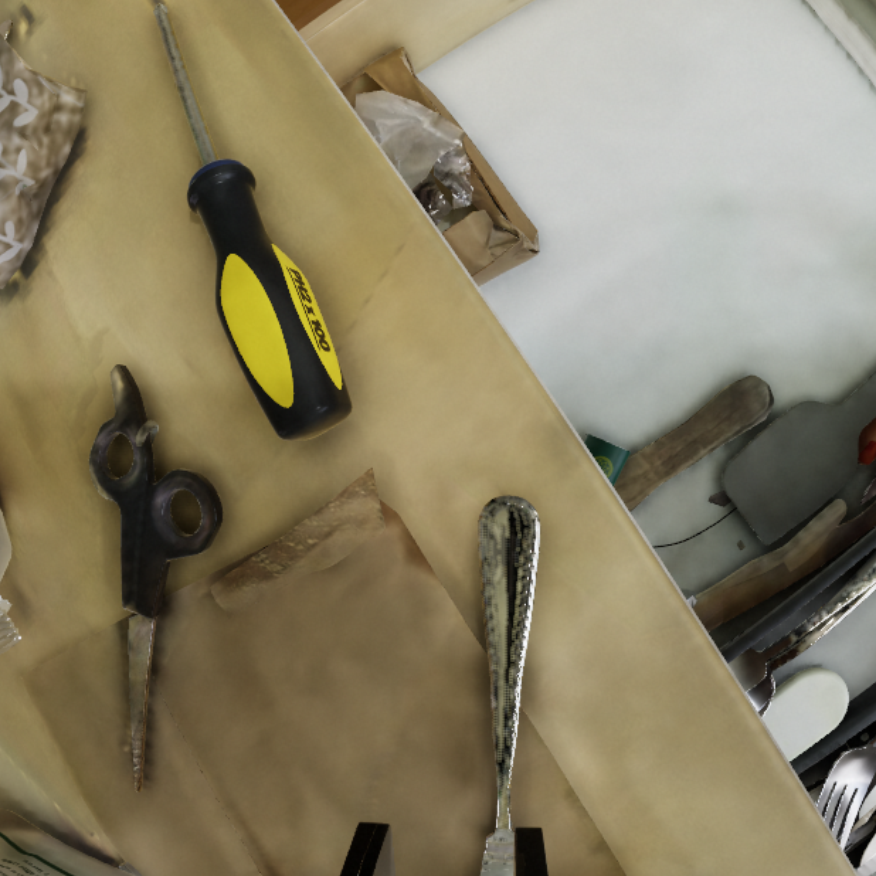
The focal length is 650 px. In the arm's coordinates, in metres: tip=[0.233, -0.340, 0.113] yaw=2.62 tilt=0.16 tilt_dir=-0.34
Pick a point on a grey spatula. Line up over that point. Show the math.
Grey spatula: at (821, 459)
Where the gripper would land: (488, 758)
Gap right in the picture: about 0.165 m
Gap up in the picture: about 0.084 m
Picture right, in the arm's axes = (cos(yaw), sin(yaw)) = (cos(2.62), sin(2.62)) = (-0.867, 0.498)
Picture up, in the arm's axes = (-sin(yaw), cos(yaw)) = (-0.498, -0.867)
Move = gap right * picture right + gap up * picture up = 0.165 * (-0.867, 0.498) + 0.084 * (-0.498, -0.867) = (-0.185, 0.009) m
Target = tip + move = (0.233, -0.340) + (-0.185, 0.009) = (0.048, -0.331) m
Length of the move = sqrt((-0.185)^2 + 0.009^2) = 0.185 m
Lined up before moving (within 0.02 m)? 0.185 >= 0.02, so no
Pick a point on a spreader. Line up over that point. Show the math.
Spreader: at (499, 537)
Where the gripper would land: (488, 758)
Gap right in the picture: about 0.004 m
Gap up in the picture: about 0.074 m
Picture right, in the arm's axes = (cos(yaw), sin(yaw)) = (cos(2.62), sin(2.62)) = (-0.867, 0.498)
Picture up, in the arm's axes = (-sin(yaw), cos(yaw)) = (-0.498, -0.867)
Move = gap right * picture right + gap up * picture up = 0.004 * (-0.867, 0.498) + 0.074 * (-0.498, -0.867) = (-0.040, -0.062) m
Target = tip + move = (0.233, -0.340) + (-0.040, -0.062) = (0.193, -0.402) m
Length of the move = sqrt((-0.040)^2 + (-0.062)^2) = 0.074 m
Lined up before moving (within 0.02 m)? 0.074 >= 0.02, so no
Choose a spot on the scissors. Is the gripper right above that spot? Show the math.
Scissors: at (143, 564)
Where the gripper would land: (488, 758)
Gap right in the picture: about -0.123 m
Gap up in the picture: about 0.056 m
Picture right, in the arm's axes = (cos(yaw), sin(yaw)) = (cos(2.62), sin(2.62)) = (-0.867, 0.498)
Picture up, in the arm's axes = (-sin(yaw), cos(yaw)) = (-0.498, -0.867)
Move = gap right * picture right + gap up * picture up = -0.123 * (-0.867, 0.498) + 0.056 * (-0.498, -0.867) = (0.079, -0.110) m
Target = tip + move = (0.233, -0.340) + (0.079, -0.110) = (0.312, -0.450) m
Length of the move = sqrt(0.079^2 + (-0.110)^2) = 0.135 m
Lined up (within 0.02 m)? 0.135 >= 0.02, so no
